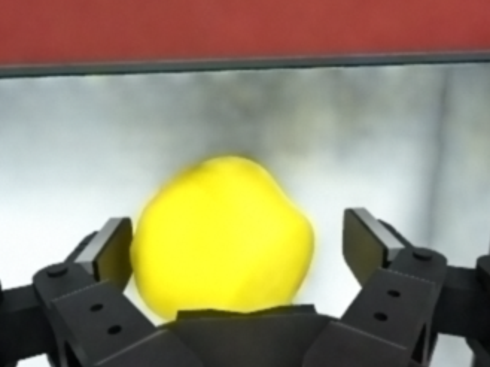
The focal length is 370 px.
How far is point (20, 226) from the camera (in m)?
0.17
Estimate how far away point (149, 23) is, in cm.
15.6
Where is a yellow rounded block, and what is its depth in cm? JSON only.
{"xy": [230, 205], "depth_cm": 12.0}
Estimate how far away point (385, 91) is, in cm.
16.4
